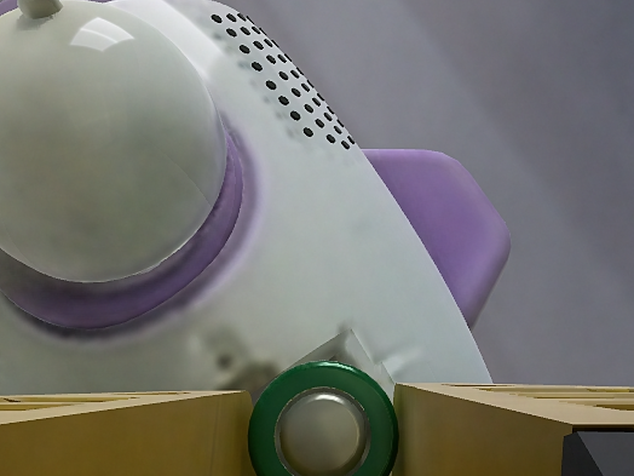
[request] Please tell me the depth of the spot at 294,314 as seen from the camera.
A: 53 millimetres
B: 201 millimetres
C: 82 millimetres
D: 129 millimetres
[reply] D
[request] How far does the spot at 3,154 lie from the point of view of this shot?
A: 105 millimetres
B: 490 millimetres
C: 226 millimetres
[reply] A
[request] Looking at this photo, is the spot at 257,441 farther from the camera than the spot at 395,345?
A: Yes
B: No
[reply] B
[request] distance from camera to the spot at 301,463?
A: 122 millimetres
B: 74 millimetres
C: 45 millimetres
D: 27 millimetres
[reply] B
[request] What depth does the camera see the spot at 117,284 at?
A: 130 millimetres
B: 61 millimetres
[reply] A
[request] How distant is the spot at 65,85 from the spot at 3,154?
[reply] 11 millimetres
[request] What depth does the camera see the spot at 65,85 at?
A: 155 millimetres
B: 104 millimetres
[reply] B
